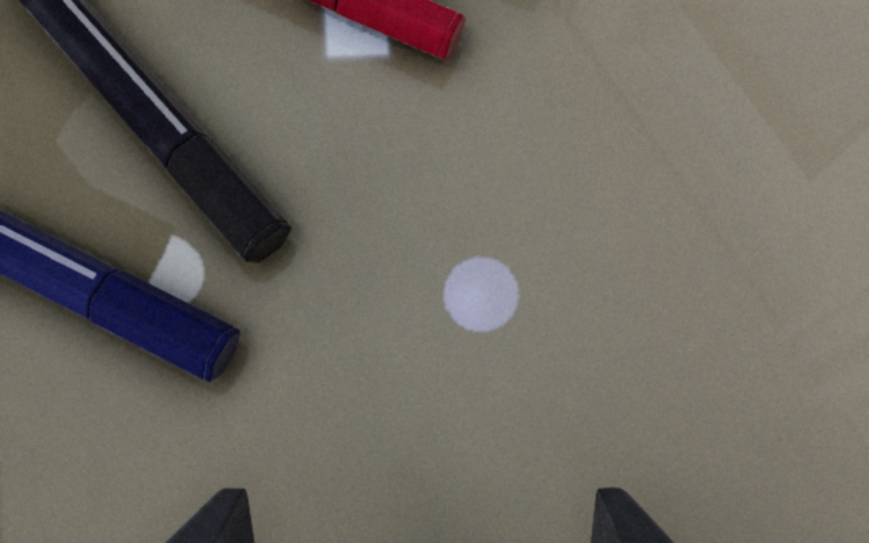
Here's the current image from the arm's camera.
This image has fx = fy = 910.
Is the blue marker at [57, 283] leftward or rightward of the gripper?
Left, that's it.
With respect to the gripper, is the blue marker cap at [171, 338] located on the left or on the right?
Looks like left.
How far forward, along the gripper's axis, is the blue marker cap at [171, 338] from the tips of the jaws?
5.9 cm ahead.
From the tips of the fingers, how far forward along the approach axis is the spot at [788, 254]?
Roughly 8.9 cm ahead of the tips.
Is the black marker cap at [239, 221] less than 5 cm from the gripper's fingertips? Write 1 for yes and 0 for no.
0
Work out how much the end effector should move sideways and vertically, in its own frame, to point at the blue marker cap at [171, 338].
It's 4.7 cm to the left and 1.3 cm down.
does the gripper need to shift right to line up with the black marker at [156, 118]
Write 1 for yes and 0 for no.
0
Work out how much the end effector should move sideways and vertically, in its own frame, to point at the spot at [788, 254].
In the gripper frame, pointing the fingers straight at the spot at [788, 254] calls for a shift of 7.6 cm to the right and 1.2 cm down.
